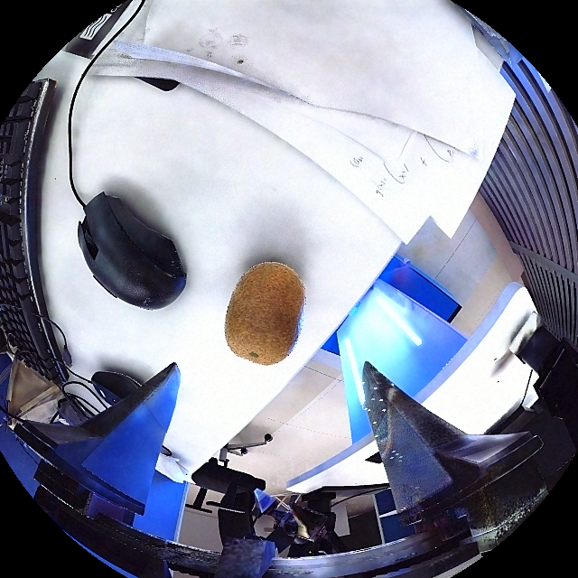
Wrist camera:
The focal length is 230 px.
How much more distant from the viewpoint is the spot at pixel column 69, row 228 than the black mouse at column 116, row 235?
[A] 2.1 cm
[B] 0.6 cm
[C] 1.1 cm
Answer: A
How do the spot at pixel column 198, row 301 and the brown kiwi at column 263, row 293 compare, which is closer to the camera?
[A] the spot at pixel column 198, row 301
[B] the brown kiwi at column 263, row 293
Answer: B
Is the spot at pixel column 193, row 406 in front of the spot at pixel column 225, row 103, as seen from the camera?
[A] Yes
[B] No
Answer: B
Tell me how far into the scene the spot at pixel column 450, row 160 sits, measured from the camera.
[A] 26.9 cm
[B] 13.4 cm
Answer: B
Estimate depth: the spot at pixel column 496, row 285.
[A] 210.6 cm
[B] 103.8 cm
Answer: B
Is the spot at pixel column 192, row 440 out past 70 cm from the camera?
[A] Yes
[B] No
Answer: B
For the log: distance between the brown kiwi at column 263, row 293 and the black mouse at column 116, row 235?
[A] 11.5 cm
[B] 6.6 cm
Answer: A
